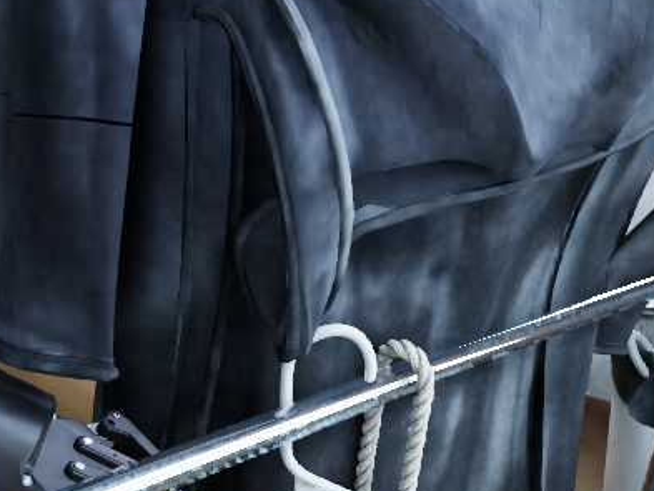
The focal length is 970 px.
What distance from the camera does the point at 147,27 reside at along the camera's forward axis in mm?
513

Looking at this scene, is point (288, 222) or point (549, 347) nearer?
point (288, 222)

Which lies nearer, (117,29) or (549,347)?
(117,29)

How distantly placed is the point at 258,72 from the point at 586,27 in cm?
17.9

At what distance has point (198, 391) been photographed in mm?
597

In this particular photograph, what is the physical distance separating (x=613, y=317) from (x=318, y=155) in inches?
16.51

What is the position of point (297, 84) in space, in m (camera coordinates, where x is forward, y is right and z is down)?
(0.479, -0.014, -0.079)

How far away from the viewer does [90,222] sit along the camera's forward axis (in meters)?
0.48

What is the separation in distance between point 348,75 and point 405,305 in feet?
0.51

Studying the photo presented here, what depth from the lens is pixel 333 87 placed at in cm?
51.1

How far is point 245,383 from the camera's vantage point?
610mm

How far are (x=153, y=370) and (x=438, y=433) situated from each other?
217 millimetres

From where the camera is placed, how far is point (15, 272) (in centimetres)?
50.6

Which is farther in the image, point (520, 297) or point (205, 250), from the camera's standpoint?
point (520, 297)

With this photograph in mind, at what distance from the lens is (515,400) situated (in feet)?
2.44

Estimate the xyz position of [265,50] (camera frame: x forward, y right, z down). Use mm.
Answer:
(479, -30, -95)

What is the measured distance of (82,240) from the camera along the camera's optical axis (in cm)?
48.3
